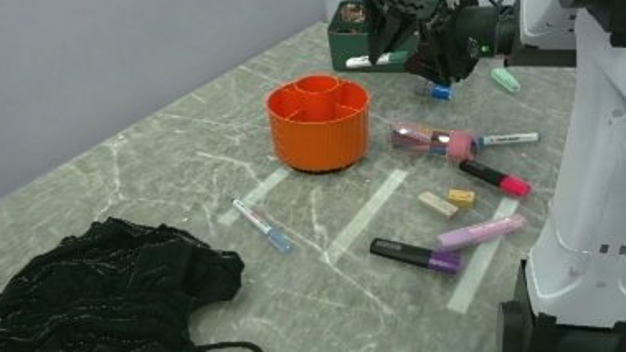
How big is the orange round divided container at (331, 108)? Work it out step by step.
Actual span ≈ 14.9 cm
Edge pixels: (317, 74), (317, 174)
Span in the image = 174 - 74 = 100 px
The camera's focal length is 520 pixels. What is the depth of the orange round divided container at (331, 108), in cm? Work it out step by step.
Distance from the camera = focal length * actual span / span in the image = 520 * 14.9 / 100 = 77.5 cm
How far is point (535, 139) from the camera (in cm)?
82.2
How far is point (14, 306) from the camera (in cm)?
50.3
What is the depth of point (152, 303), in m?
0.50
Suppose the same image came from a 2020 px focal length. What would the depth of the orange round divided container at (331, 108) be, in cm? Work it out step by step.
Distance from the camera = focal length * actual span / span in the image = 2020 * 14.9 / 100 = 301.0 cm
